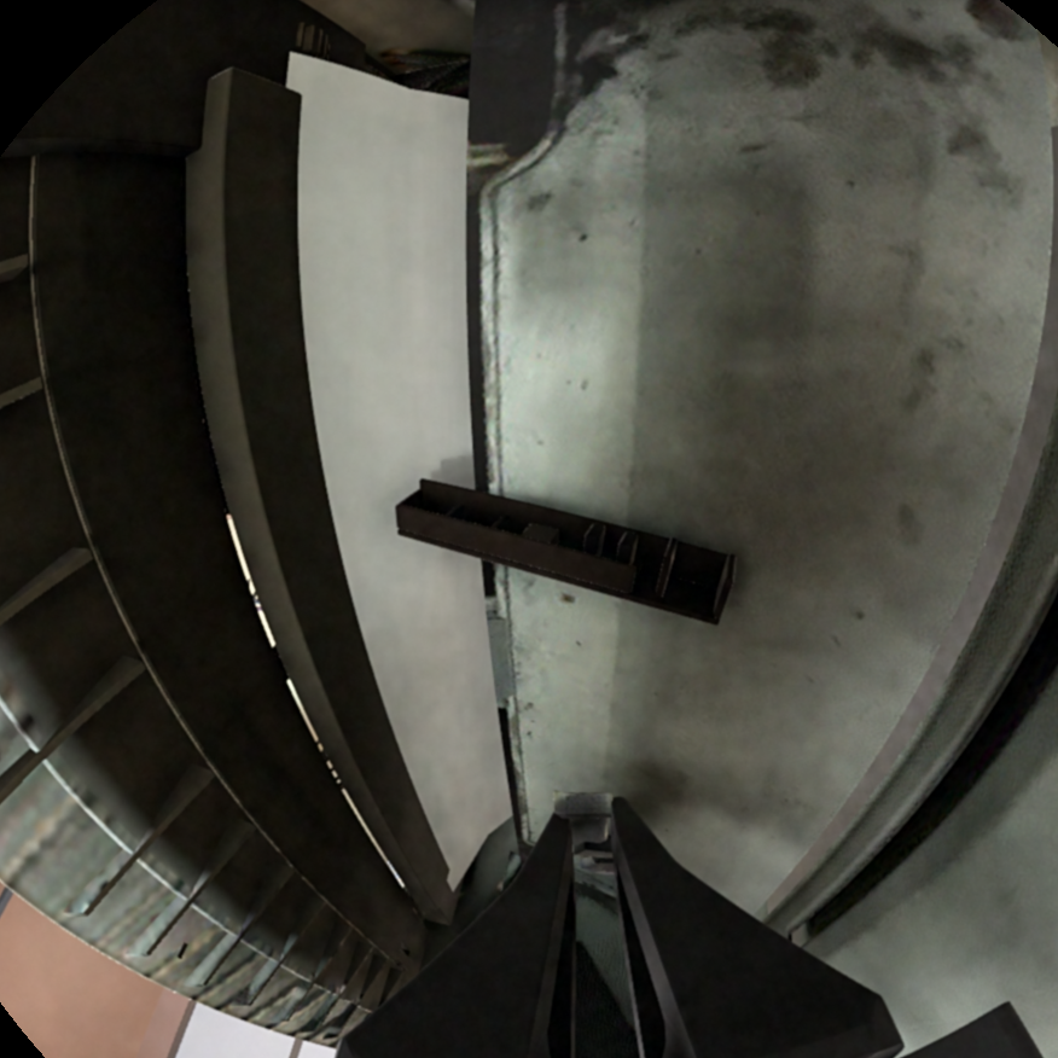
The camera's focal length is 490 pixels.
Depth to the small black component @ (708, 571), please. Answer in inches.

About 3 in from the camera.

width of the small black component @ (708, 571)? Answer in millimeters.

Close to 13 mm.

